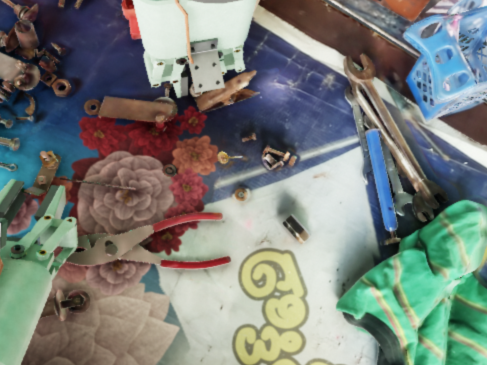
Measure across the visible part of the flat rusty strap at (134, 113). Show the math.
True size ≈ 9.3 cm
Edges: (88, 113), (175, 114)
Size in pixels = sqrt((175 - 88)^2 + (114 - 113)^2) = 87 px
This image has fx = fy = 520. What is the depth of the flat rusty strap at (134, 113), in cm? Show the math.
Depth = focal length * true size / size in pixels = 520 * 9.3 / 87 = 55.6 cm
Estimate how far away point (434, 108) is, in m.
0.60
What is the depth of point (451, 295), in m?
0.57
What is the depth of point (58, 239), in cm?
44.4
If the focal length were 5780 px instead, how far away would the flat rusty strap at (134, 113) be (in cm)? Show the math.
Depth = focal length * true size / size in pixels = 5780 * 9.3 / 87 = 617.9 cm
